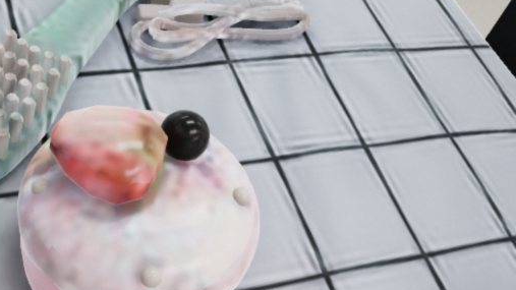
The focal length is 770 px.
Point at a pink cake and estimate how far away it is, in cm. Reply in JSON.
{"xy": [138, 198], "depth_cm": 19.6}
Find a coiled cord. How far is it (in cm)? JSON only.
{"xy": [176, 17], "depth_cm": 29.9}
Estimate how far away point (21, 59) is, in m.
0.245
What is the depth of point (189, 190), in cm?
20.5
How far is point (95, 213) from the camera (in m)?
0.196
